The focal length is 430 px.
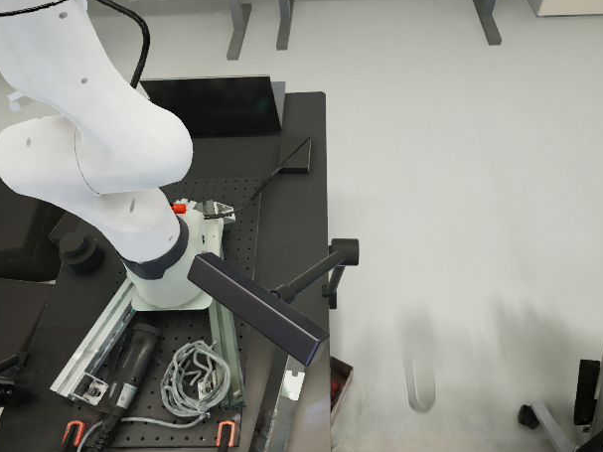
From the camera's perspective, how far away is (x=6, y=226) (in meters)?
1.643

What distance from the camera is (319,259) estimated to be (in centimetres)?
93.7

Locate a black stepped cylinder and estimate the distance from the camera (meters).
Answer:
(75, 250), 0.910 meters

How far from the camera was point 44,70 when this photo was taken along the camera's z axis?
1.507ft

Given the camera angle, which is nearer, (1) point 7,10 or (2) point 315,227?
(1) point 7,10

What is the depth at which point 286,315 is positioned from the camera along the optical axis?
442 mm

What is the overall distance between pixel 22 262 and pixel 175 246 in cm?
127.0

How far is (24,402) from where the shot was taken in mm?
801

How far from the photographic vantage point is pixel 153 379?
79.6 centimetres

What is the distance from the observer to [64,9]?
17.57 inches

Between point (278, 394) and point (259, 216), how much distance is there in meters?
0.419

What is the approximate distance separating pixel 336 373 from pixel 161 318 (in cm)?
80.3

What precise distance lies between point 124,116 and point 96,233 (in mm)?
591

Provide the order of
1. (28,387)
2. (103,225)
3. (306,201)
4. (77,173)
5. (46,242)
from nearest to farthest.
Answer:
1. (77,173)
2. (103,225)
3. (28,387)
4. (306,201)
5. (46,242)

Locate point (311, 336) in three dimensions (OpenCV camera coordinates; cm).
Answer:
(1.0, 10.9, 42.6)

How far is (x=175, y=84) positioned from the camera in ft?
3.352

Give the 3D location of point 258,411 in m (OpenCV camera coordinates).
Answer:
(-0.075, 0.327, 0.760)

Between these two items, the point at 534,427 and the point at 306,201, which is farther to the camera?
the point at 534,427
